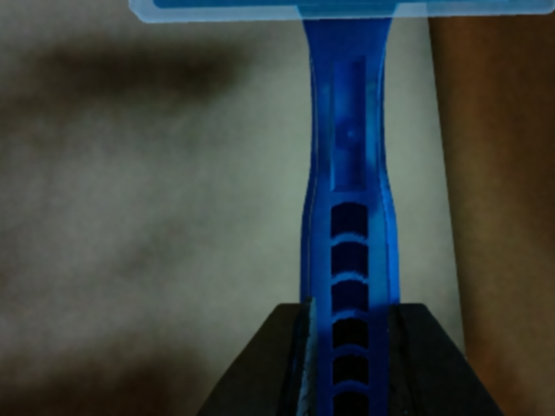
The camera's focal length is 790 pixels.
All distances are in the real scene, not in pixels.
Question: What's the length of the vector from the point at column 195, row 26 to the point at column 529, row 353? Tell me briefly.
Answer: Roughly 9.5cm in a straight line.

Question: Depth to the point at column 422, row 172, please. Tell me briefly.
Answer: 17.8cm or so.

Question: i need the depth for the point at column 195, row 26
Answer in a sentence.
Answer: That's 16.3cm.

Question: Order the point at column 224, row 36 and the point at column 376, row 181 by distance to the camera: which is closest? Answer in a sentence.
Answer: The point at column 376, row 181 sits closer.

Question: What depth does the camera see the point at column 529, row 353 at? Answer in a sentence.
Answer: The point at column 529, row 353 sits about 15.6cm away.

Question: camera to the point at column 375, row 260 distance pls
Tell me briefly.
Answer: Roughly 8.8cm.

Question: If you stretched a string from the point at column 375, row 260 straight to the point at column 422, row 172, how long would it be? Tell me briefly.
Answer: Roughly 9.4cm in a straight line.

